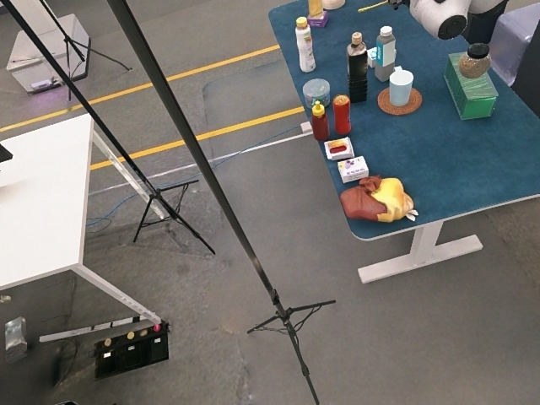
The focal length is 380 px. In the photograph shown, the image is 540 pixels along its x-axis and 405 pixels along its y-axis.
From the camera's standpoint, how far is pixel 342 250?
74.85 inches

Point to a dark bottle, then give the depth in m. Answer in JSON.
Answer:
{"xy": [353, 51], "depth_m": 1.264}

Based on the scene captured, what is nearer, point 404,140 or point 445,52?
point 404,140

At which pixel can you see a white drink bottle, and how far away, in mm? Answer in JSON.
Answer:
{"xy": [305, 41], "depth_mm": 1479}

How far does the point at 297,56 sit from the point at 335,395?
4.767 feet

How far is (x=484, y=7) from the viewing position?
0.965 meters

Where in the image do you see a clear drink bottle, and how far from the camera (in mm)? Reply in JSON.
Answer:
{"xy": [387, 66], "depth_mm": 1418}

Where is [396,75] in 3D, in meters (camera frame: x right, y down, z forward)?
(0.452, -0.455, 1.348)

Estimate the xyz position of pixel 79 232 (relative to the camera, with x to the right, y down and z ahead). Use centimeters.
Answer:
(-65.8, 10.4, 130.2)

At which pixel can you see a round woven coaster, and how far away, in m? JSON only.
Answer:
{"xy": [414, 99], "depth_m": 1.386}

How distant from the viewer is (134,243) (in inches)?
85.86

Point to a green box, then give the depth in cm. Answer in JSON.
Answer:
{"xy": [466, 91], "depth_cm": 124.0}

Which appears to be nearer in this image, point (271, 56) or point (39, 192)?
point (39, 192)

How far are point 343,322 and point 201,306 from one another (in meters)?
0.703

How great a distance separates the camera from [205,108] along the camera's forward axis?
8.897 ft

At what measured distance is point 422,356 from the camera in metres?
1.569

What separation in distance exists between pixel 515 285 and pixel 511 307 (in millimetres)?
106

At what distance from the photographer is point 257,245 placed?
6.606 feet

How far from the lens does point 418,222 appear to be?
112.1cm

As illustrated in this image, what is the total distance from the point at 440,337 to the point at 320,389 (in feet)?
1.826

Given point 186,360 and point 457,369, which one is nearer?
point 457,369

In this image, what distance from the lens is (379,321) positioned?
1.680 metres
